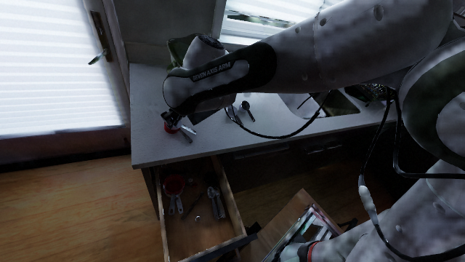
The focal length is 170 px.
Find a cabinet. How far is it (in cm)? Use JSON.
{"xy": [293, 161], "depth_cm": 128.4}
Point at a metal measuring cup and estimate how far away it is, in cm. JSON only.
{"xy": [245, 107], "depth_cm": 90.3}
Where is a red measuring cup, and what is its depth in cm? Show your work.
Location: (175, 187)
Opposite edges: (174, 175), (174, 213)
Span in pixels = 213 - 175 = 38 px
Physical span ~ 15.4 cm
Depth = focal length * physical span / span in pixels = 170 * 15.4 / 38 = 68.9 cm
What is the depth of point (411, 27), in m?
0.159
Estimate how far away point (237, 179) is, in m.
1.148
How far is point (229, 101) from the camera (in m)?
0.419
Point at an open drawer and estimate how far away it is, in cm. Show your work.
Location: (224, 235)
Opposite edges: (160, 215), (236, 207)
Span in pixels = sqrt((236 - 160)**2 + (215 - 207)**2) = 76 px
Physical span ~ 26.9 cm
Depth = focal length * physical span / span in pixels = 170 * 26.9 / 76 = 60.2 cm
